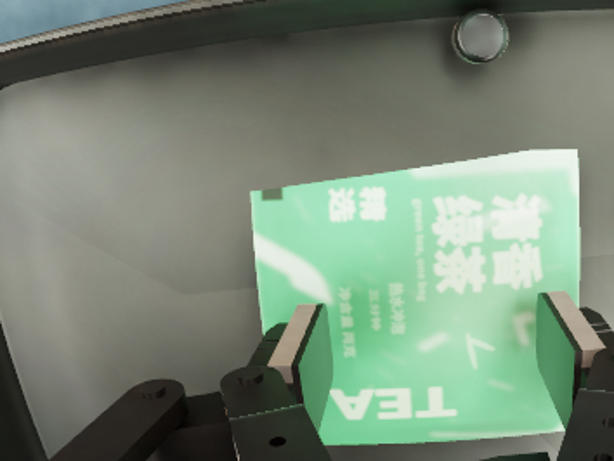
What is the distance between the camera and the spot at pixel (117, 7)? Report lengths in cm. Roughly 16.3 centimetres from the viewpoint.
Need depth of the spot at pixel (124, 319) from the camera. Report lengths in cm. 18.4 centimetres.
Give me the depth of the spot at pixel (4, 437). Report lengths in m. 0.182 metres from the camera.
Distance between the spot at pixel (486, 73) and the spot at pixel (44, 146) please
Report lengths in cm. I get 12.8 centimetres.
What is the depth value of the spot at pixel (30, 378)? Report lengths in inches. The spot at pixel (30, 378) sits about 7.5 inches away.
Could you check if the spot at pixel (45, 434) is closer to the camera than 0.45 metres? Yes
